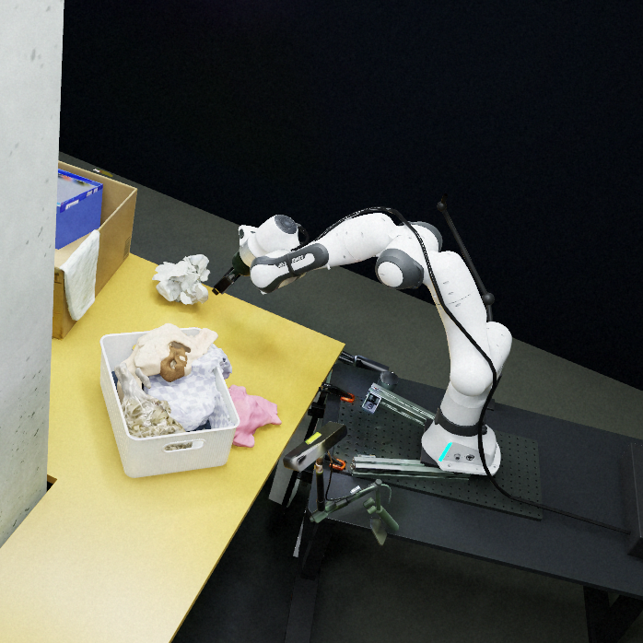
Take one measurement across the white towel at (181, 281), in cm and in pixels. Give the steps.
Physical size ≈ 13.5 cm
Edges: (179, 261), (185, 303)
Apparent size = √((185 − 179)² + (303 − 261)²) = 42 px
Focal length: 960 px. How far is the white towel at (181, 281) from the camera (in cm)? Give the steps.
Depth = focal length × physical size ÷ apparent size = 960 × 13.5 ÷ 42 = 308.6 cm
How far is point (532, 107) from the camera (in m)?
3.767
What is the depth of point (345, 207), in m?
4.346
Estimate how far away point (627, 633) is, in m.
3.337
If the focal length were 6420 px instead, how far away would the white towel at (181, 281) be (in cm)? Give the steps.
Depth = focal length × physical size ÷ apparent size = 6420 × 13.5 ÷ 42 = 2063.6 cm
